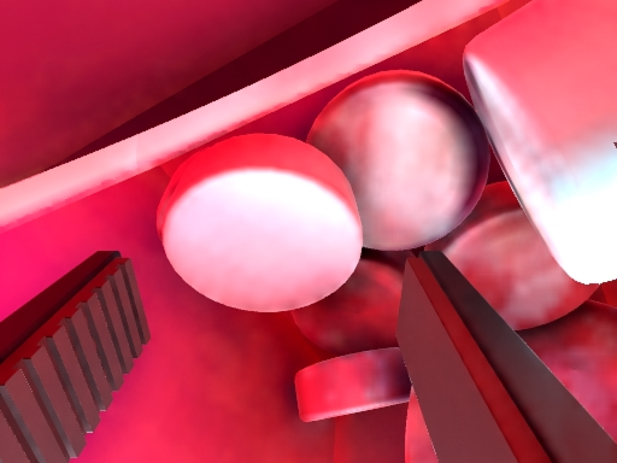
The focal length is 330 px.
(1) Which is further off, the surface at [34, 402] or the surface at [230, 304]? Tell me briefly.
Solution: It's the surface at [230, 304].
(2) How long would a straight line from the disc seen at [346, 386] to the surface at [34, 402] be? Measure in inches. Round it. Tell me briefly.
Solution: It's about 3 inches.
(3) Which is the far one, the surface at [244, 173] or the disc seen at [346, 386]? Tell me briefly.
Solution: the disc seen at [346, 386]
